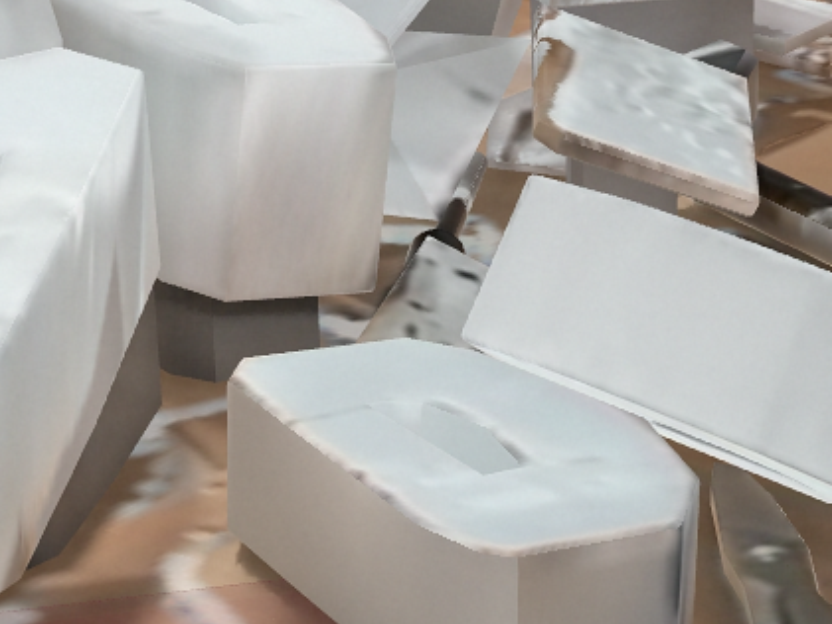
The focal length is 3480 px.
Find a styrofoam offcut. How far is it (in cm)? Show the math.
Pixel: (655, 119)
Edges: (533, 73), (754, 146)
Apparent size = sqrt((754 - 533)**2 + (146 - 73)**2) = 233 px
Real size ~ 3.6 cm
Depth = focal length * real size / apparent size = 3480 * 3.6 / 233 = 53.8 cm
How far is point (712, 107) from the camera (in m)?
0.54
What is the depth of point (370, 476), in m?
0.41
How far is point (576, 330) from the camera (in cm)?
42.1
